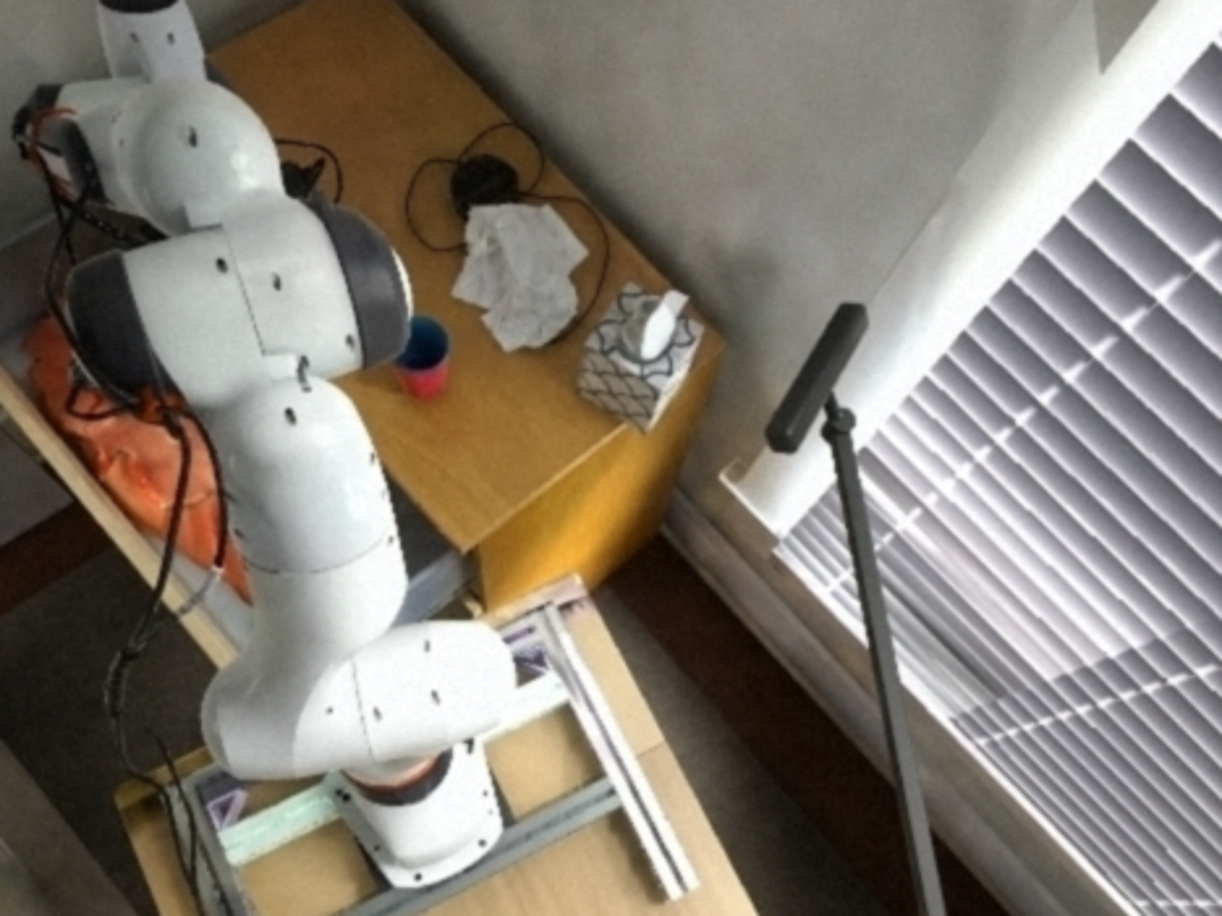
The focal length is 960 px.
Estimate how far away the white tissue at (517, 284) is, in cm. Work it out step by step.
True span: about 19.8 cm
Edges: (503, 348), (535, 206)
Span in the image = sqrt((535 - 503)^2 + (348 - 206)^2) = 146 px
Distance = focal length * true span / span in the image = 960 * 19.8 / 146 = 130.2 cm
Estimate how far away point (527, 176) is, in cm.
139.1
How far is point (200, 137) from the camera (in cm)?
61.2
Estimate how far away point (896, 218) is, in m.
1.020
